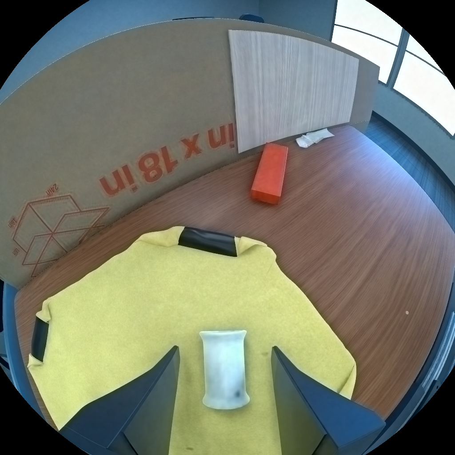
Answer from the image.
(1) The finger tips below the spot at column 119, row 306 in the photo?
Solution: Yep.
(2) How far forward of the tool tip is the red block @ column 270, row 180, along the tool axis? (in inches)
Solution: Looks like 2.7 inches.
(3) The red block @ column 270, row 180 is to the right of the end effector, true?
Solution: Yep
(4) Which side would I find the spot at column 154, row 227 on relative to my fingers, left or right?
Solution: It's left for the spot at column 154, row 227.
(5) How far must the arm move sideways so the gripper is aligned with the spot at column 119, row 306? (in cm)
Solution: About 8.7 centimetres to the left.
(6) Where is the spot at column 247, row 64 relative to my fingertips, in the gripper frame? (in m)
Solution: The hand-frame displacement from the fingertips to the spot at column 247, row 64 is 0.021 metres to the right, 0.243 metres up and 0.015 metres forward.
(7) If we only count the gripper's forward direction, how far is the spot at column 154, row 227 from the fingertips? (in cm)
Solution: Looks like 6.2 centimetres.
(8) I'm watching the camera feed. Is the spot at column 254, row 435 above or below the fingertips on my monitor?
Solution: The spot at column 254, row 435 appears below the fingertips in the image.
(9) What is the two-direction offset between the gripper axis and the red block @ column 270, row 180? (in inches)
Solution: It's 1.7 inches to the right and 5.2 inches up.
